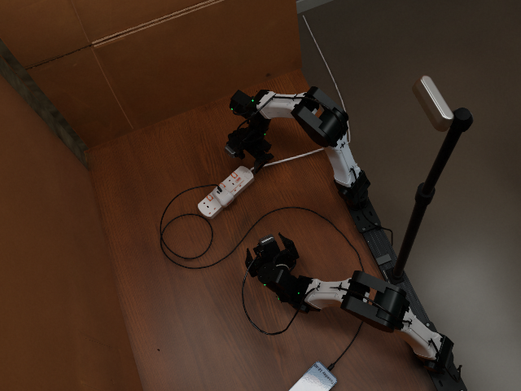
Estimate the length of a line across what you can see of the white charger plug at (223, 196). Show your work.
Real span ≈ 6.8 cm
Opposite edges: (214, 188), (230, 203)
Apparent span = √((230 - 214)² + (203 - 188)²) = 22 px
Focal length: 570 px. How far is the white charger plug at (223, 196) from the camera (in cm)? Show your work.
Depth = focal length · real span / apparent span = 570 · 6.8 / 22 = 176.2 cm
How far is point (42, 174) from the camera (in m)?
1.474
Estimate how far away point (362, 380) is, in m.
1.537
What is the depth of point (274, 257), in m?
1.468
